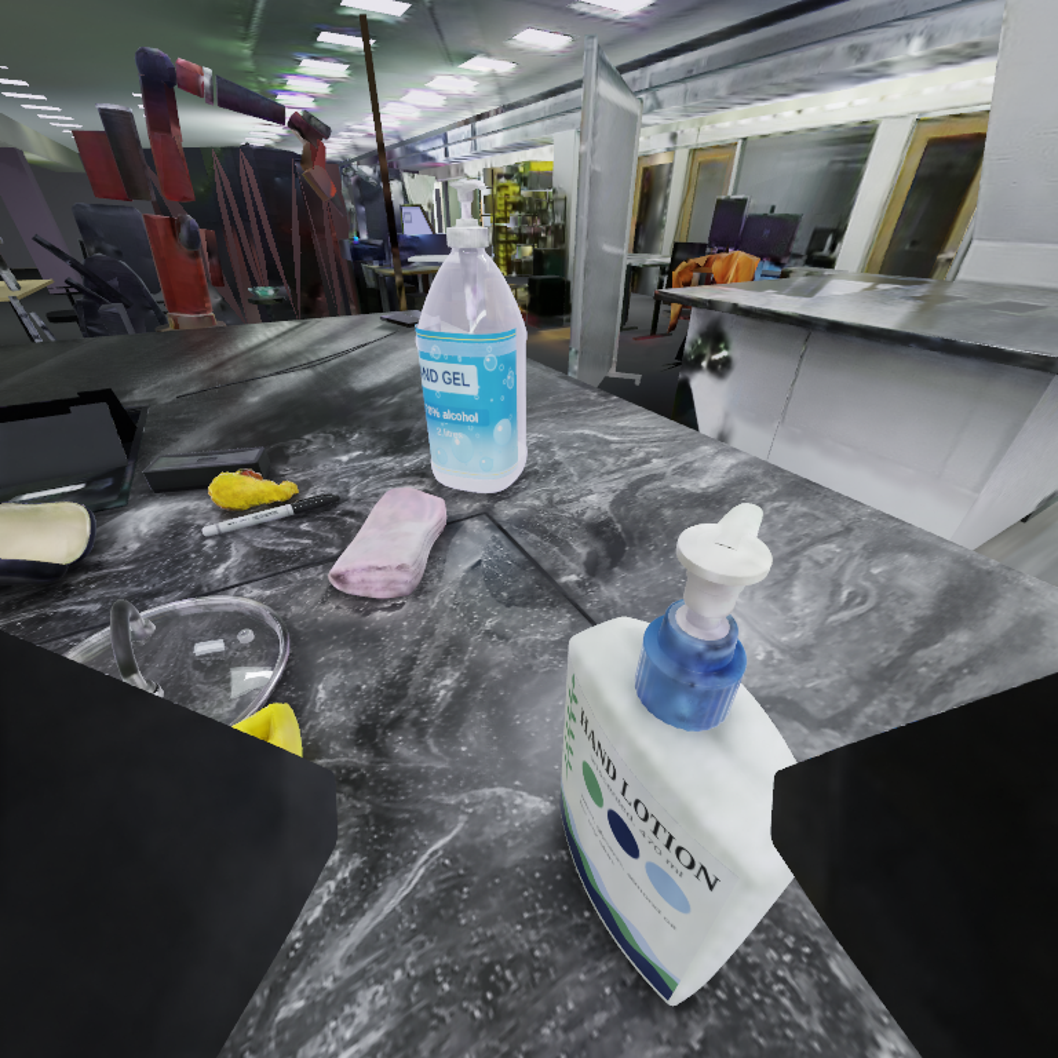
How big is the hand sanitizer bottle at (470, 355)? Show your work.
Real size: about 24.5 cm
Edge pixels: (469, 248), (472, 491)
Apparent size = sqrt((472 - 469)^2 + (491 - 248)^2) = 243 px
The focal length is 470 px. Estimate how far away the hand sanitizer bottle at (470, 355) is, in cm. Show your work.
Distance from the camera = focal length * real size / apparent size = 470 * 24.5 / 243 = 47.4 cm
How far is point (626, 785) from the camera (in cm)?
15.2
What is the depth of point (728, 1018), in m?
0.195
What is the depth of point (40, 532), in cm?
44.9
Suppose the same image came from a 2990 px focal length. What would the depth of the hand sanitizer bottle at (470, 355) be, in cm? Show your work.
Distance from the camera = focal length * real size / apparent size = 2990 * 24.5 / 243 = 301.5 cm
